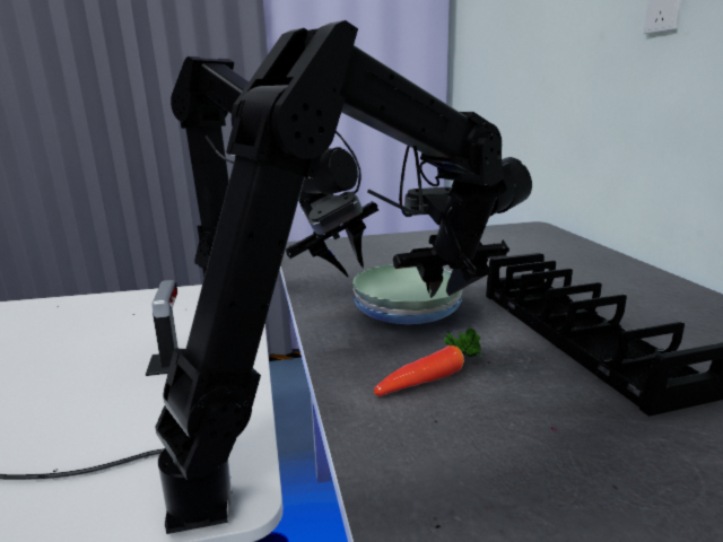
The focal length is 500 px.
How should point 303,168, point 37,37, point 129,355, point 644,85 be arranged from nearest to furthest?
point 303,168 < point 129,355 < point 644,85 < point 37,37

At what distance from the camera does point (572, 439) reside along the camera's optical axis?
22.41 inches

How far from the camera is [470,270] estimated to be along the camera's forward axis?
0.653 metres

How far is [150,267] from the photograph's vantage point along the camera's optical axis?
6.682ft

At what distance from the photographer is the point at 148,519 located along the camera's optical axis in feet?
1.584

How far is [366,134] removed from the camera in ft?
6.860

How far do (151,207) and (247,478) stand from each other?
1.681 meters

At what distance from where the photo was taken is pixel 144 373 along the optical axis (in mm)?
739

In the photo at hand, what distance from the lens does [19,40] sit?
172.0cm

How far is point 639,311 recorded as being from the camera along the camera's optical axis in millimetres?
894

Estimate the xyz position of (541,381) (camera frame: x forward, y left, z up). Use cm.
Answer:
(68.7, -24.8, -15.2)

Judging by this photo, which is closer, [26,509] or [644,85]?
[26,509]

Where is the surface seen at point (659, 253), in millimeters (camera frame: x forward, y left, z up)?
(1113, -668, 39)

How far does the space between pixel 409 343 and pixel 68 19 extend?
169.8 centimetres

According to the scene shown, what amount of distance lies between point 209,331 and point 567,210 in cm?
125.0

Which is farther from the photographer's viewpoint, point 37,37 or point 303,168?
point 37,37

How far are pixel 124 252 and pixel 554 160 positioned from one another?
5.314 feet
